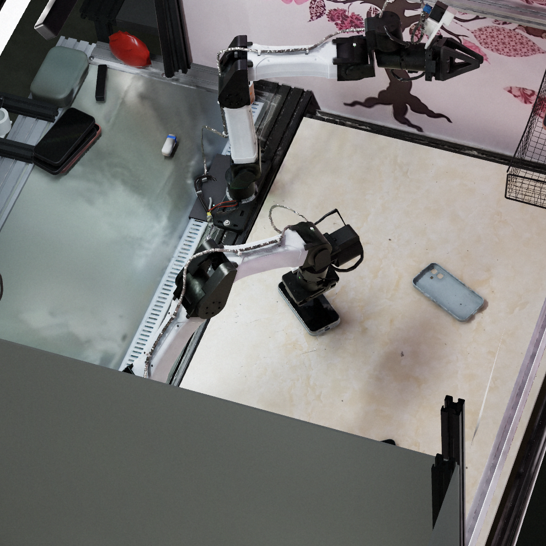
**From this vantage point, how far off is the red packet at pixel x=137, y=50?
A) 16.0 ft
B) 5.3 ft
C) 27.9 ft
D) 9.2 ft**
A)

**From this vantage point, how far off is the grey box at pixel x=60, y=70?
A) 154.8 ft
B) 34.1 ft
C) 72.7 ft
D) 16.0 ft**
D)

**From this vantage point, how far off is the surface at x=510, y=223?
A) 26.9 ft
B) 15.1 ft
C) 47.7 ft**
B)

